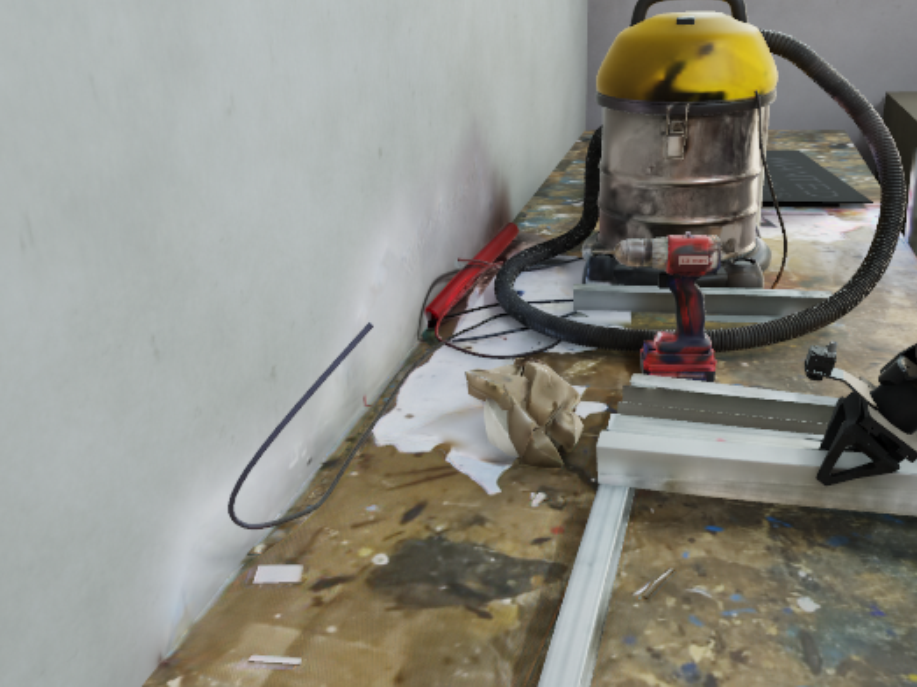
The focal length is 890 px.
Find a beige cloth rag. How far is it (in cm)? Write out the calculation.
Pixel: (530, 389)
Endpoints: (485, 426), (579, 401)
Span in the image = sqrt((579 - 485)^2 + (426 - 401)^2) = 97 px
Actual span ≈ 13.6 cm
Depth = focal length * actual span / span in the image = 890 * 13.6 / 97 = 124.8 cm
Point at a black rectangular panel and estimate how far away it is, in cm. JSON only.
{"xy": [803, 188], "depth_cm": 234.4}
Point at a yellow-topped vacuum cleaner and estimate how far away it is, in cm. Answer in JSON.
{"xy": [702, 158], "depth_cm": 160.8}
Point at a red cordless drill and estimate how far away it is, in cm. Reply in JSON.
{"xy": [693, 251], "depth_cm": 135.1}
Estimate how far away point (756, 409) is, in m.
1.19
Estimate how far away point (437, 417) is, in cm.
135.8
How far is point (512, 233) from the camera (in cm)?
215.4
